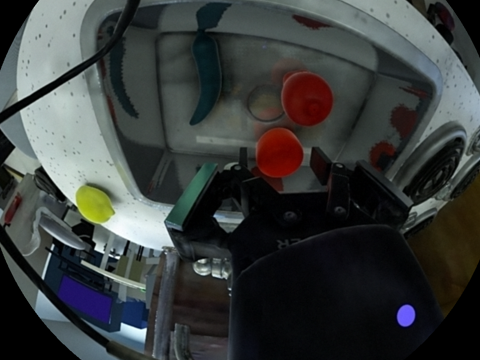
In the wrist view, how should the gripper be shifted to sit in line with the surface at column 339, row 104, in meters? Use signs: + is right and up.
(0.06, 0.05)
you're the gripper. is the surface at column 334, row 120 less than 0.12 meters from your fingertips? Return a boolean.
true
What is the up/down distance the TCP must travel in the tool frame to align with the surface at column 345, row 96, in meters? Positive means up.
0.06
Which way, and how far, should the hand shift sideways to be centered on the surface at column 345, row 96, in meters? Count right as positive.
0.07
What distance is the surface at column 339, row 104 from the camera at, in meters?
0.15
